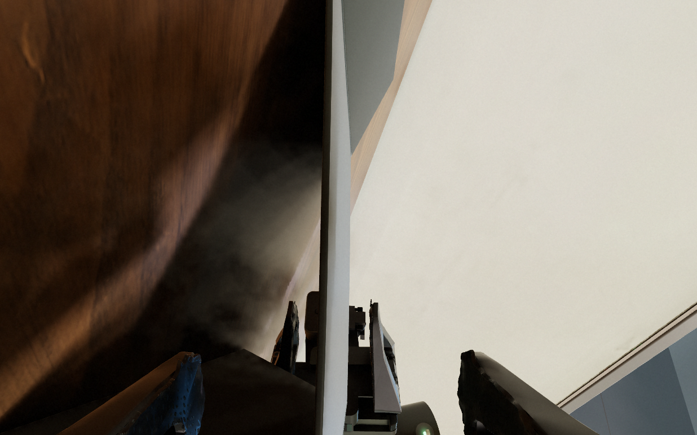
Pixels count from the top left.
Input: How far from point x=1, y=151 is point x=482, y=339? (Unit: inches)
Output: Best guess: 21.8 in.
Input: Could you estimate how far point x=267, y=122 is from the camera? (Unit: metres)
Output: 0.148 m.
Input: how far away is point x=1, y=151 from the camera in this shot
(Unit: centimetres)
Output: It's 6.3 cm away.
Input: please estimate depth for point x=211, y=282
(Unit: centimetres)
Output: Approximately 17.1 cm.
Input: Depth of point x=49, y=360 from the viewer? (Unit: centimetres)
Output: Looks like 9.7 cm.
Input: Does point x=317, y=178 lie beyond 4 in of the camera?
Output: yes
